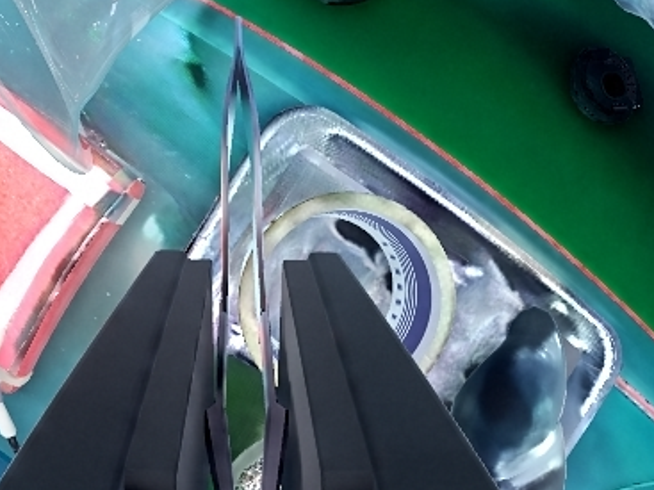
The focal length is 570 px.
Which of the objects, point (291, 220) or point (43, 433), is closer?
point (43, 433)

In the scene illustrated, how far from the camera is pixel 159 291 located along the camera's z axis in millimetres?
54

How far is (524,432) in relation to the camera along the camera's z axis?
0.277 meters

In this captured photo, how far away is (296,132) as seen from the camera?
286mm

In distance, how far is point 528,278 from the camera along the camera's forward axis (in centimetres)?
30.2

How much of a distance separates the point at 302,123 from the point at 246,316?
0.111m

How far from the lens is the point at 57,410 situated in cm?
3.3

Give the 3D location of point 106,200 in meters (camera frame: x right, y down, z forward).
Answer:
(-0.103, -0.023, 0.255)

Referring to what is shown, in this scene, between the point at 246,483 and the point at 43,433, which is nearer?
the point at 43,433

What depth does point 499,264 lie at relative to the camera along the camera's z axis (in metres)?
0.303

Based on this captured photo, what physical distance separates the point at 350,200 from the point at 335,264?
0.160 m

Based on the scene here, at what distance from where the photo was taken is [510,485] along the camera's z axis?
0.290 meters

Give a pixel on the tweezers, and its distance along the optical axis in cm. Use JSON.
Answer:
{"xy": [271, 435], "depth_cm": 5.2}

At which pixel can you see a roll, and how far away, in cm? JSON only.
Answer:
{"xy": [407, 234], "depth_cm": 23.5}

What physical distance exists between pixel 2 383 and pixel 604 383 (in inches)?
13.25

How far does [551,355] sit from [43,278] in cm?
26.5

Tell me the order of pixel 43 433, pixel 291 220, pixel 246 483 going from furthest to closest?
pixel 246 483, pixel 291 220, pixel 43 433

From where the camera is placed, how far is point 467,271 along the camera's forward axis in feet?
1.020

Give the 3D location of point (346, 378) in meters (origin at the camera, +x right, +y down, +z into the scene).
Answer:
(0.002, 0.010, 0.041)
